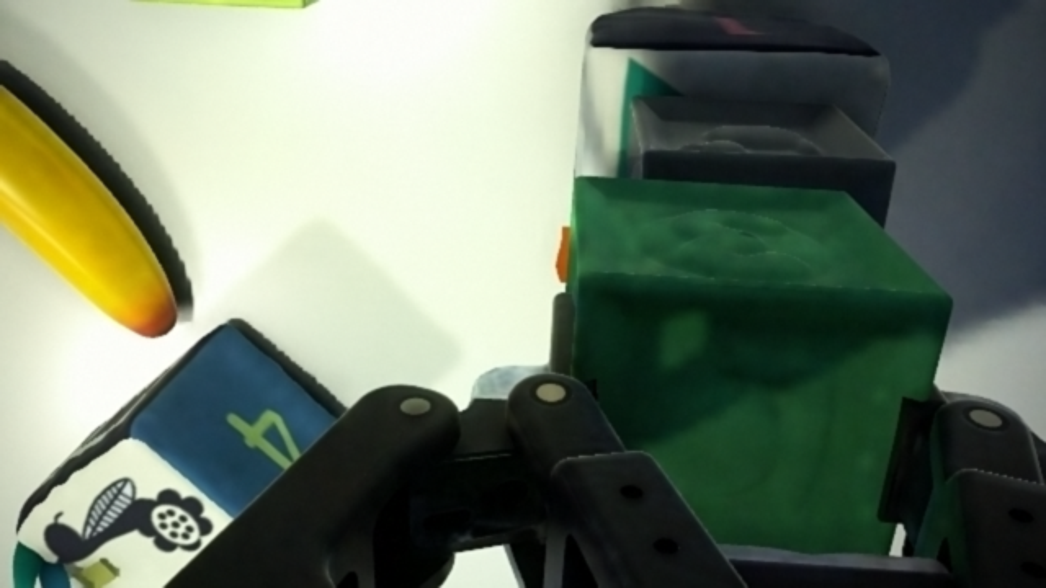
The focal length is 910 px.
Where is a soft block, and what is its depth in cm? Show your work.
Position in the image: (752, 53)
Opposite edges: (580, 93), (890, 83)
Apparent size = √((890 - 580)² + (93 - 83)²) = 310 px
Real size ≈ 8.2 cm
Depth = focal length × real size / apparent size = 910 × 8.2 / 310 = 24.1 cm
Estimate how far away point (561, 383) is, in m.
0.128
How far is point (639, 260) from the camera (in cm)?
14.5
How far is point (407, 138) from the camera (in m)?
0.333
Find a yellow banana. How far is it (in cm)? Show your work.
Position in the image: (36, 175)
Opposite edges: (37, 256), (106, 187)
Apparent size = √((106 - 37)² + (256 - 187)²) = 98 px
Real size ≈ 3.5 cm
Depth = focal length × real size / apparent size = 910 × 3.5 / 98 = 32.5 cm
